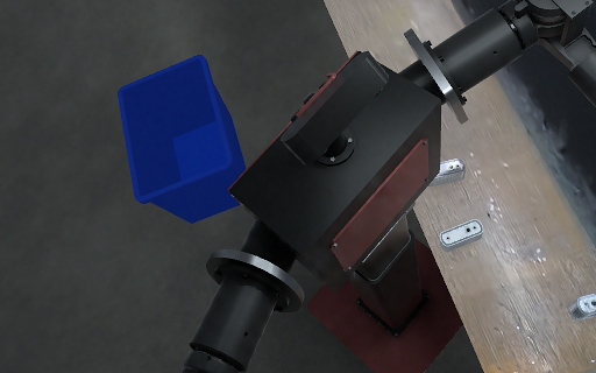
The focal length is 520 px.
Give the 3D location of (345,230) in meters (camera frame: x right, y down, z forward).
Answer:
(0.072, 0.066, 0.794)

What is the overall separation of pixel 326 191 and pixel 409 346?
124.0 cm

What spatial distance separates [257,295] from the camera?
31.04 inches

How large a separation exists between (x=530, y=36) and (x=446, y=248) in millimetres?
536

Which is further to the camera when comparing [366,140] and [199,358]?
[366,140]

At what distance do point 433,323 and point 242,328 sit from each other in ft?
4.07

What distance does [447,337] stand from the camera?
71.09 inches

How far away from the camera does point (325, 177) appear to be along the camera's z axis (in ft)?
2.55

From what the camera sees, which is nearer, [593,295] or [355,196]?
[355,196]

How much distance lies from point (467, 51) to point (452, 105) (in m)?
0.09

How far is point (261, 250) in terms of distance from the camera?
2.709 ft

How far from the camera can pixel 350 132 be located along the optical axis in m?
0.79

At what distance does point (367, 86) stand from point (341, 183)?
18.1 cm

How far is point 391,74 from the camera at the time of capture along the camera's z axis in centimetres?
82.0

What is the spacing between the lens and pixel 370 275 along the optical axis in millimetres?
1169

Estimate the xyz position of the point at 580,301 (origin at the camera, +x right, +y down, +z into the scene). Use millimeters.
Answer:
(574, 233, 1059)

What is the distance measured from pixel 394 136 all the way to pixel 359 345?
1266 millimetres

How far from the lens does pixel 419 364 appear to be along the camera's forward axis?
1.79m

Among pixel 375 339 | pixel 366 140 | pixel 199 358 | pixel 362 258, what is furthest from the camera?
pixel 375 339

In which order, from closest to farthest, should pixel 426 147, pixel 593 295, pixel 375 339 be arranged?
pixel 426 147 < pixel 593 295 < pixel 375 339

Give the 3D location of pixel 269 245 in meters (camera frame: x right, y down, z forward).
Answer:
(-0.045, 0.094, 0.831)

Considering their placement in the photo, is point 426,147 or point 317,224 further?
point 426,147

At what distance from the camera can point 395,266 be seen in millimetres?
1225
